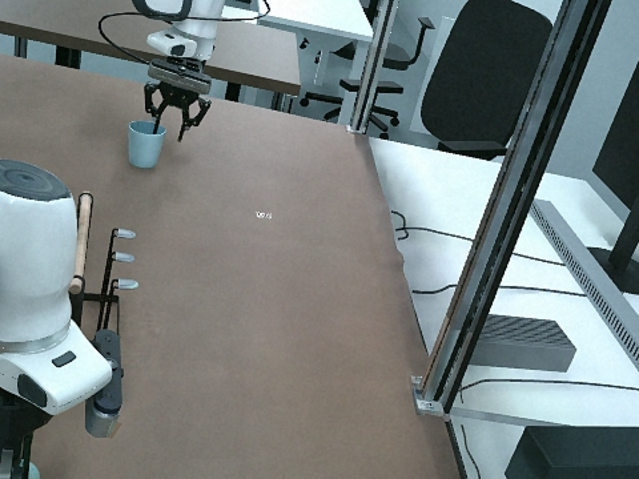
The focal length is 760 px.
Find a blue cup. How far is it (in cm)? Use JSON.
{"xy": [145, 156], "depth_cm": 159.2}
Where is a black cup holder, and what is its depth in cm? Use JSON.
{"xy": [83, 213], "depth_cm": 102.0}
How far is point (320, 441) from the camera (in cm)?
100.1
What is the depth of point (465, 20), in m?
2.838
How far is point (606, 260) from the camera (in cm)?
176.9
